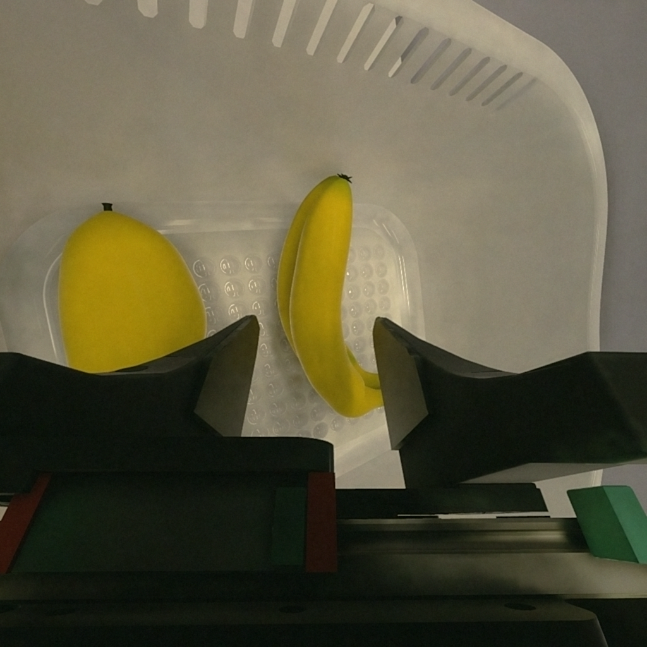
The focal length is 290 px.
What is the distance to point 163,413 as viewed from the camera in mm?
69

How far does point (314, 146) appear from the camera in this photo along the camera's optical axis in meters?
0.15

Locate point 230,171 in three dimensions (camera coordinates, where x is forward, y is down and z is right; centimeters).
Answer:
(15.5, -8.2, -5.0)

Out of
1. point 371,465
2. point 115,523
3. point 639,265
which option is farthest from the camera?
point 371,465

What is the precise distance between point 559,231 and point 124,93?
9.42 inches

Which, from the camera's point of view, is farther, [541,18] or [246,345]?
[541,18]

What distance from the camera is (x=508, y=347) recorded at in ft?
0.74

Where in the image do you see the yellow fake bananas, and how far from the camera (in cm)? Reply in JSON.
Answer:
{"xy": [302, 273], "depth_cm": 15.7}

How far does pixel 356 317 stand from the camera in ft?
0.87

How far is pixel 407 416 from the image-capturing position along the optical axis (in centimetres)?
10.0

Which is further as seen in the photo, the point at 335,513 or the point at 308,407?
the point at 308,407

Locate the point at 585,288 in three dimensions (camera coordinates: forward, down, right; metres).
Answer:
(0.184, -0.022, 0.168)

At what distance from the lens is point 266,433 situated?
230 millimetres

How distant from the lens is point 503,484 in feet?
0.24

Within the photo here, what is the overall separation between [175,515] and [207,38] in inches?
4.63

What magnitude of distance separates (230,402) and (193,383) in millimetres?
28

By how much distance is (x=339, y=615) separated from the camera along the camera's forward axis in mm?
24

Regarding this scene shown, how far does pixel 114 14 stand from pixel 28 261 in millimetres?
141
